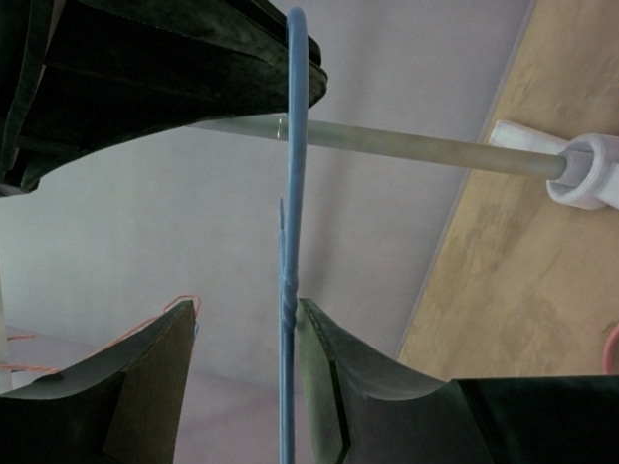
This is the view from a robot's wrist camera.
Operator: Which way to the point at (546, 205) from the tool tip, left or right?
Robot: right
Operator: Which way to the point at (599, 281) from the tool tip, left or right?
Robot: right
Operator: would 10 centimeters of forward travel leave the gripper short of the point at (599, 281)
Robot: no
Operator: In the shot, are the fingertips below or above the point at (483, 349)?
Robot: above
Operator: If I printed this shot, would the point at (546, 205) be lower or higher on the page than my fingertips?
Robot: higher
